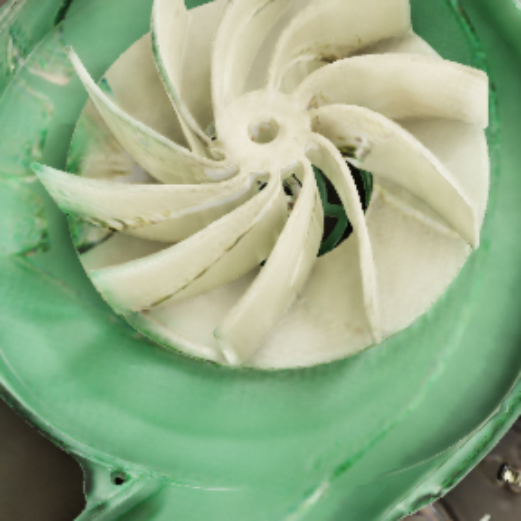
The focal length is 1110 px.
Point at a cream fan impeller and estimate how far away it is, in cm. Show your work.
Location: (161, 228)
Opposite edges: (43, 184), (487, 184)
Size in the image = 487 - 43 = 444 px
Physical size ~ 13.0 cm
Distance = focal length * physical size / size in the image = 1110 * 13.0 / 444 = 32.5 cm
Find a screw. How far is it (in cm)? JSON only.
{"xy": [505, 469], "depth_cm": 33.2}
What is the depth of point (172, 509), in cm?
30.5
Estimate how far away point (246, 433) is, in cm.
31.6
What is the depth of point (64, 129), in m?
0.349
